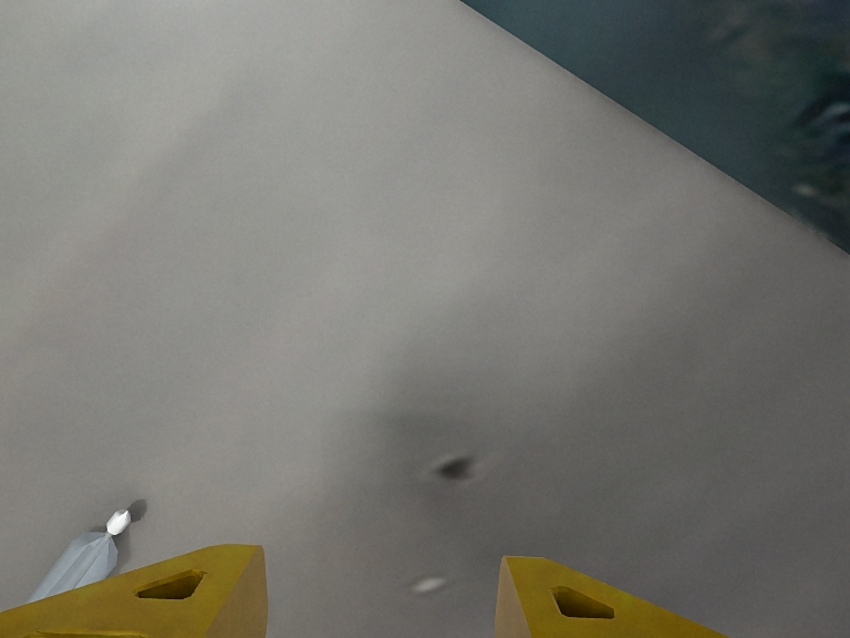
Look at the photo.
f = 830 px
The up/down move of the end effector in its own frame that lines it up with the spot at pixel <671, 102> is 4.0 centimeters up.
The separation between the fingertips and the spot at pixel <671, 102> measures 7.9 centimeters.
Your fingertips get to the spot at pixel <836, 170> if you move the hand 6.6 centimeters right, 3.1 centimeters up and 5.2 centimeters forward.
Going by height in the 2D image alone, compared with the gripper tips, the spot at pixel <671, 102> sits higher.
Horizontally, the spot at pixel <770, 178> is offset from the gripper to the right.
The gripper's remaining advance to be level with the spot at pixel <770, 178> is 5.2 centimeters.
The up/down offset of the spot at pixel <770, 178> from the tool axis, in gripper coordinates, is 2.9 centimeters up.
